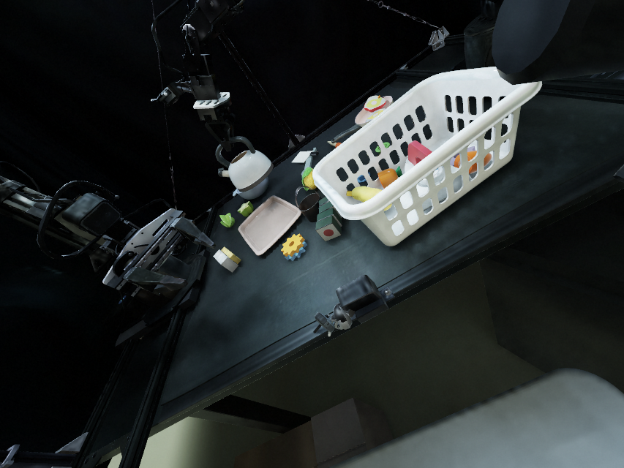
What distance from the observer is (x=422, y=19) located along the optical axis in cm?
73.9

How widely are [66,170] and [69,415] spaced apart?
0.659 meters

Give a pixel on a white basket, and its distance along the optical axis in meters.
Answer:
(480,85), 0.306 meters

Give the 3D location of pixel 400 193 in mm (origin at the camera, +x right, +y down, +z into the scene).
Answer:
(104, -47, 258)

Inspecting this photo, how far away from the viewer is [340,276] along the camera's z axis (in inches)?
14.54

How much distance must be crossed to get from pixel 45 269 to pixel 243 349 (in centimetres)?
60.6

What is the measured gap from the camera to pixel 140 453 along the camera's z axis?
0.372 meters

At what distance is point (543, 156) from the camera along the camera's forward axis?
0.296m

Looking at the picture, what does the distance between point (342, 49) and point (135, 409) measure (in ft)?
3.536

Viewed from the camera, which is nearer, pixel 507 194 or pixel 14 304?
pixel 507 194

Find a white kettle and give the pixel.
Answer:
[246,162]

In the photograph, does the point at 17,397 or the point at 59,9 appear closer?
the point at 17,397

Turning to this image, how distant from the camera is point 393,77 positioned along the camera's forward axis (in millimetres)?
808

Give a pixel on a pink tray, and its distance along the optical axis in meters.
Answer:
(276, 218), 0.624 meters

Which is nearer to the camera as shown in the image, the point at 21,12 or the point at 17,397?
the point at 17,397

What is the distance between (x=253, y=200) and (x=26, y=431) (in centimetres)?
66.6

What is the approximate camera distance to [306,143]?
35.10 inches

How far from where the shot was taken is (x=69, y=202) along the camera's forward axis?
0.435 meters

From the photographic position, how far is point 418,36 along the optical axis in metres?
0.764

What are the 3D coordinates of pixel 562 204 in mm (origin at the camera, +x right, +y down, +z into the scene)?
(289, -34, 247)
